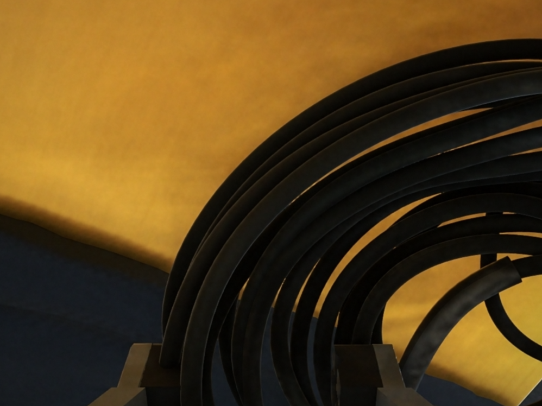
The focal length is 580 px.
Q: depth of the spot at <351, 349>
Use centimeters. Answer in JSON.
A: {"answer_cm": 14.1}
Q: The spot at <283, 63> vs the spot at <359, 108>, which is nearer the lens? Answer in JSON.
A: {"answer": "spot at <359, 108>"}
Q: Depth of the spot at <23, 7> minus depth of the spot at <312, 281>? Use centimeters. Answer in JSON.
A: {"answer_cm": 3.9}
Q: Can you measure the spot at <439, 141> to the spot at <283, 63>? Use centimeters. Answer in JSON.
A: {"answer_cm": 8.9}
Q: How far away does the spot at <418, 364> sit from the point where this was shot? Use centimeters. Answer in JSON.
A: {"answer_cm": 14.6}
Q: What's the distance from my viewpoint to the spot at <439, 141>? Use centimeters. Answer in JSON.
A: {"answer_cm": 12.8}
